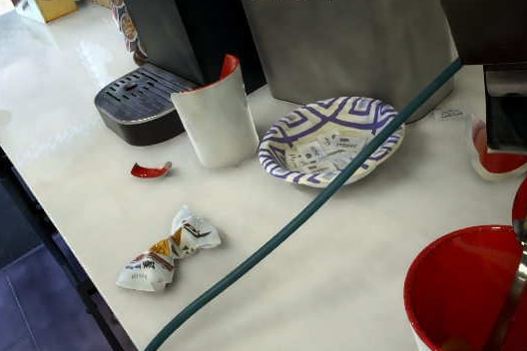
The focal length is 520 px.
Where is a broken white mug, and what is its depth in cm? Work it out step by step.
Location: (223, 116)
Endpoints: (185, 130), (247, 102)
Size in the image = √((247 − 185)² + (130 − 102)²) = 68 px
Physical size ≈ 7.7 cm
Distance from the camera = focal length × physical size ÷ size in the image = 520 × 7.7 ÷ 68 = 58.9 cm
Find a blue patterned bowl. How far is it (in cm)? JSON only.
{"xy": [292, 129], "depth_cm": 58.8}
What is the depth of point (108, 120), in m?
0.755
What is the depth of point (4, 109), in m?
1.000
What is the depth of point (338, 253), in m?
0.444
